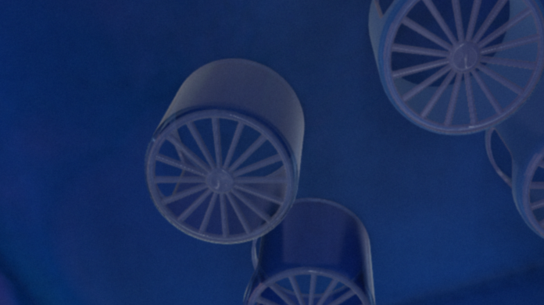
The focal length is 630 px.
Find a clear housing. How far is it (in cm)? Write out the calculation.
Location: (302, 235)
Opposite edges: (249, 283), (373, 283)
Size in pixels = 373 - 249 = 124 px
Physical size: about 5.0 cm
Distance from the camera = focal length * physical size / size in pixels = 630 * 5.0 / 124 = 25.4 cm
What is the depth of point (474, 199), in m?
0.285
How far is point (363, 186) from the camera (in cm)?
28.2
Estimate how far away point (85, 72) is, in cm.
25.6
